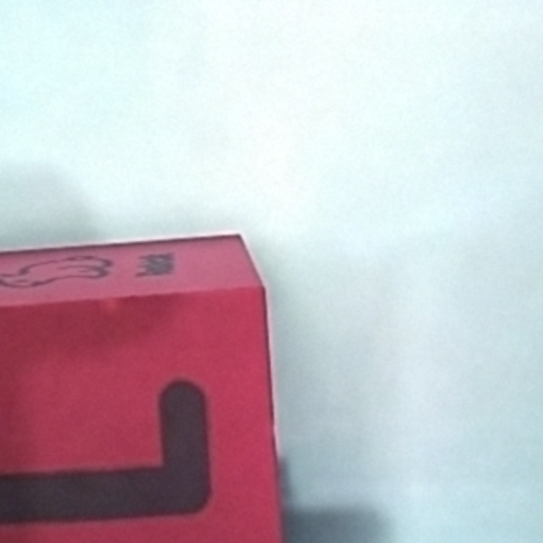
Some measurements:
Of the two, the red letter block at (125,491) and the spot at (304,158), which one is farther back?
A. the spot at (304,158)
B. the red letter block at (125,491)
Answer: A. the spot at (304,158)
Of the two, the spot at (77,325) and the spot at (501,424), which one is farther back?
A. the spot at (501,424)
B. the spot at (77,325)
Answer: A. the spot at (501,424)
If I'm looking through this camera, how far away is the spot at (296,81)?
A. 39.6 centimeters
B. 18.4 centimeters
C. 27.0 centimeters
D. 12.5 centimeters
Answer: B. 18.4 centimeters
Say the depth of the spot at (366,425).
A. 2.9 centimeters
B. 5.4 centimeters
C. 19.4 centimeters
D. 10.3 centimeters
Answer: C. 19.4 centimeters
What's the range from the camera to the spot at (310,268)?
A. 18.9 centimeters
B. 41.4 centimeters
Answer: A. 18.9 centimeters
